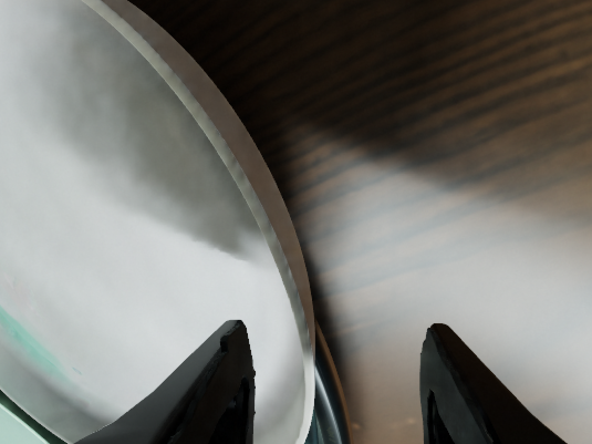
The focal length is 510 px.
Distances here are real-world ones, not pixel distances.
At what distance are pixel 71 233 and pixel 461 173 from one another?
0.362 ft

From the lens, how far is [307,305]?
0.098 m

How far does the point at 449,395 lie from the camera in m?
0.070

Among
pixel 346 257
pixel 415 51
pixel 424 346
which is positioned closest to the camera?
pixel 424 346

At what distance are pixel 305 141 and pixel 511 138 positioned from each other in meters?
0.053

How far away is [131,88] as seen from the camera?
4.19 inches

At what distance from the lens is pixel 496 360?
14.3 centimetres

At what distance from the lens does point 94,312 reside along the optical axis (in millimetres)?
157

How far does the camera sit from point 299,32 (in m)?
0.122

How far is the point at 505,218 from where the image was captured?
0.126 meters

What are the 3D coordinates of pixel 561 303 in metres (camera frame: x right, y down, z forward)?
(0.076, 0.022, 0.130)

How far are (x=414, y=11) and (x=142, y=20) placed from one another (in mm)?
63

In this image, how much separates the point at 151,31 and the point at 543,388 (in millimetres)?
147

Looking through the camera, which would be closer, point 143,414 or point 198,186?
point 143,414

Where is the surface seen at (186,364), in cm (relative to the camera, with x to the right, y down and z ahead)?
(-1.7, 2.2, 7.5)

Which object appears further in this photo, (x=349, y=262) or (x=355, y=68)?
(x=349, y=262)

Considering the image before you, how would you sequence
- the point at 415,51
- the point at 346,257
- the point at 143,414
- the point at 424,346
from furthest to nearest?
the point at 346,257 → the point at 415,51 → the point at 424,346 → the point at 143,414

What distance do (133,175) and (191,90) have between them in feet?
0.150

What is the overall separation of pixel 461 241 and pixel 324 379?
0.173 feet

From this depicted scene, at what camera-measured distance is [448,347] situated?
8.0cm

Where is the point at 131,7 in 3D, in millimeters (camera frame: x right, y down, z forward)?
(-31, -41, 87)

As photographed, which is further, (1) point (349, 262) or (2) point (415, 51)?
(1) point (349, 262)

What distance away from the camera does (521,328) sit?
0.447 feet
